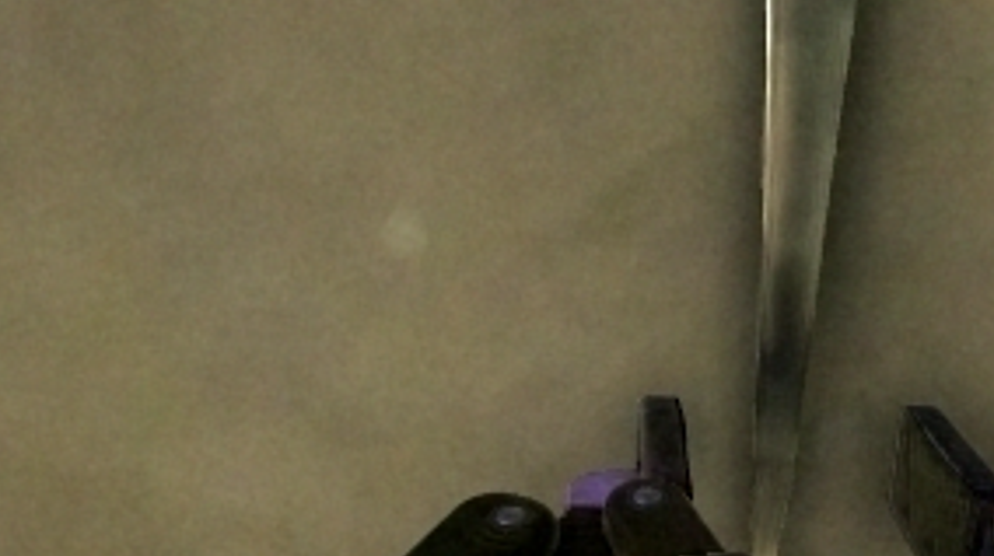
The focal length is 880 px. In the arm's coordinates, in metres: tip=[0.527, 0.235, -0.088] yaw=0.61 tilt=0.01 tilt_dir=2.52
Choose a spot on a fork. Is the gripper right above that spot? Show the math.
Fork: at (799, 113)
Where the gripper would land: (780, 436)
Error right in the image ≈ -0.001 m
Error up in the image ≈ 0.061 m
Image right, in the arm's axes = (cos(yaw), sin(yaw)) = (cos(0.61), sin(0.61)) = (0.820, 0.573)
Image up, in the arm's axes = (-sin(yaw), cos(yaw)) = (-0.573, 0.820)
Move = error right * image right + error up * image up = -0.001 * (0.820, 0.573) + 0.061 * (-0.573, 0.820) = (-0.036, 0.049) m
Target = tip + move = (0.527, 0.235) + (-0.036, 0.049) = (0.491, 0.284) m
Length of the move = sqrt((-0.036)^2 + 0.049^2) = 0.061 m
Lined up (within 0.02 m)? 0.061 >= 0.02, so no
